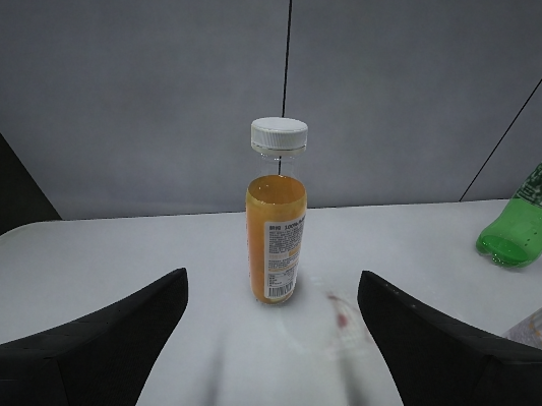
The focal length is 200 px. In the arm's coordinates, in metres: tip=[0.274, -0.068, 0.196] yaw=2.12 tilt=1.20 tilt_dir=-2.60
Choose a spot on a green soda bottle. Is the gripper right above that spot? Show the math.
Green soda bottle: pixel (535, 213)
Going straight down, the gripper lands at: (270, 357)
Error right in the picture ≈ 0.317 m
Error up in the picture ≈ 0.113 m
Picture right, in the arm's axes = (cos(yaw), sin(yaw)) = (cos(2.12), sin(2.12)) = (-0.522, 0.853)
Picture up, in the arm's axes = (-sin(yaw), cos(yaw)) = (-0.853, -0.522)
Move = error right × picture right + error up × picture up = 0.317 × (-0.522, 0.853) + 0.113 × (-0.853, -0.522) = (-0.262, 0.211) m
New position = tip + move = (0.274, -0.068) + (-0.262, 0.211) = (0.012, 0.143) m
Distance to move = √((-0.262)² + 0.211²) = 0.336 m
Lined up (within 0.02 m)? 0.336 ≥ 0.02, so no
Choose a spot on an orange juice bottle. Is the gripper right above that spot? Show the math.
Orange juice bottle: pixel (288, 203)
Going straight down, the gripper lands at: (270, 357)
Error right in the picture ≈ 0.009 m
Error up in the picture ≈ 0.049 m
Picture right, in the arm's axes = (cos(yaw), sin(yaw)) = (cos(2.12), sin(2.12)) = (-0.522, 0.853)
Picture up, in the arm's axes = (-sin(yaw), cos(yaw)) = (-0.853, -0.522)
Move = error right × picture right + error up × picture up = 0.009 × (-0.522, 0.853) + 0.049 × (-0.853, -0.522) = (-0.046, -0.018) m
New position = tip + move = (0.274, -0.068) + (-0.046, -0.018) = (0.228, -0.086) m
Distance to move = √((-0.046)² + (-0.018)²) = 0.049 m
Lined up (within 0.02 m)? 0.049 ≥ 0.02, so no
